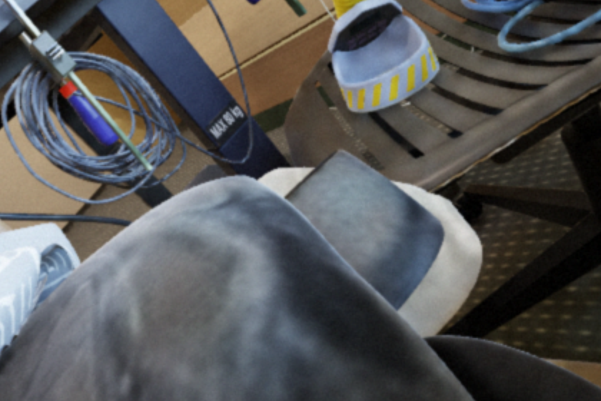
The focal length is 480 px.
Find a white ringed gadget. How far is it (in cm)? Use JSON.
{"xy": [371, 58], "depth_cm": 47.2}
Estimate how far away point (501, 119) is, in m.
0.28
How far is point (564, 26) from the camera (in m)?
0.36
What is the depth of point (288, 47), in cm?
164.5
